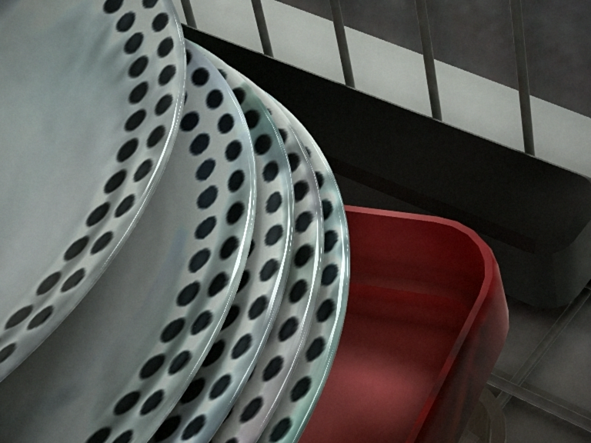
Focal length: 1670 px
Question: The point at (343, 32) further away than the point at (244, 289)? Answer in JSON.
Answer: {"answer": true}

Question: How far does the camera sit from the point at (264, 398)? (Unit: millimeters) Answer in JSON.
Answer: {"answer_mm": 384}

Question: Estimate how far from the lens the point at (205, 228) is. (Unit: millimeters) Answer in JSON.
Answer: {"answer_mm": 425}

